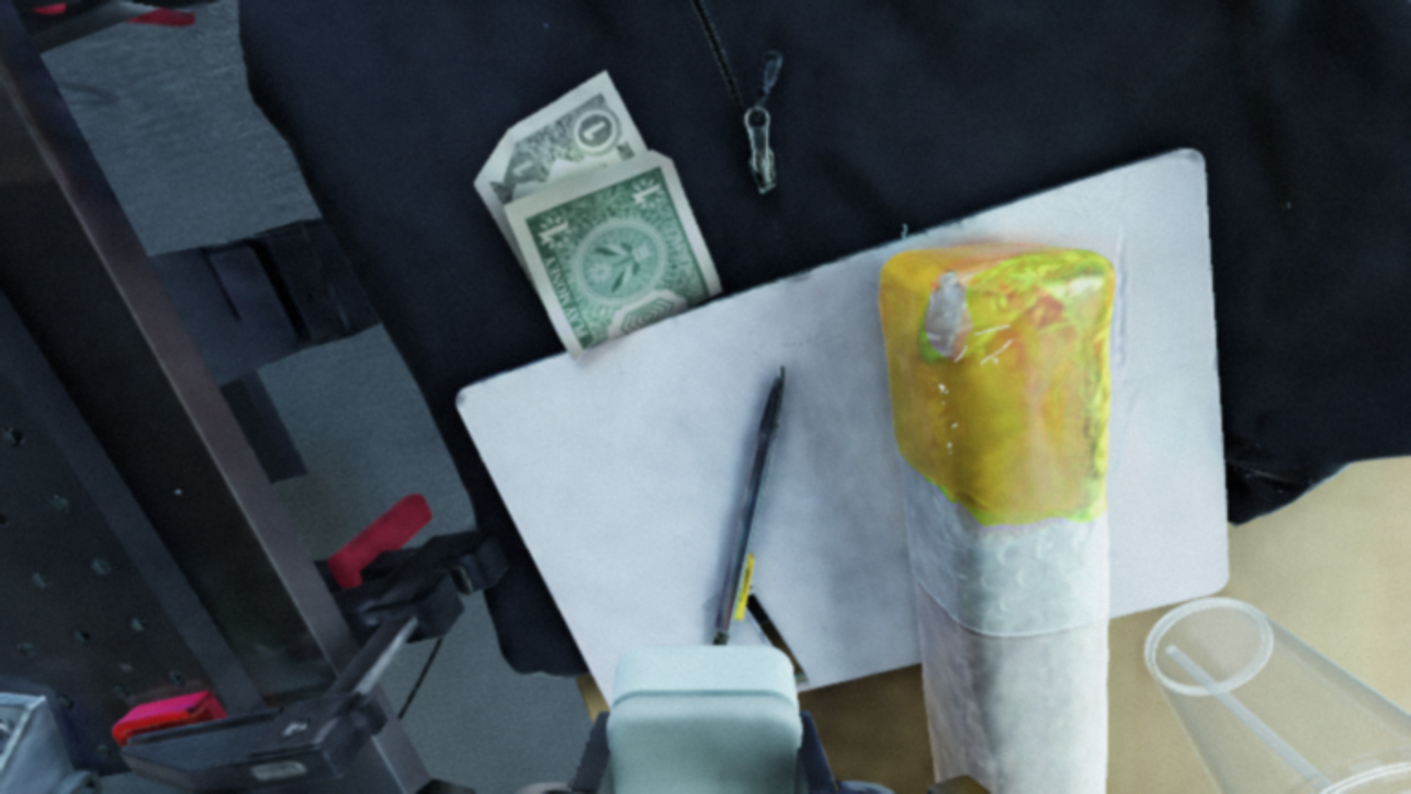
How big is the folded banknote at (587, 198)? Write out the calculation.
Actual size ≈ 8.9 cm
Edge pixels: (538, 110), (656, 321)
Size in pixels = sqrt((656 - 538)^2 + (321 - 110)^2) = 242 px
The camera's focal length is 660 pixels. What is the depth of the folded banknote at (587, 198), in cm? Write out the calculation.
Distance from the camera = focal length * actual size / size in pixels = 660 * 8.9 / 242 = 24.3 cm
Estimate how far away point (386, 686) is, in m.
1.297
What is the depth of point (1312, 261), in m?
0.238
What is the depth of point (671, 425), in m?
0.276
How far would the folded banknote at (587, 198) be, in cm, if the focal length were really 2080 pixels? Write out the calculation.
Distance from the camera = focal length * actual size / size in pixels = 2080 * 8.9 / 242 = 76.5 cm
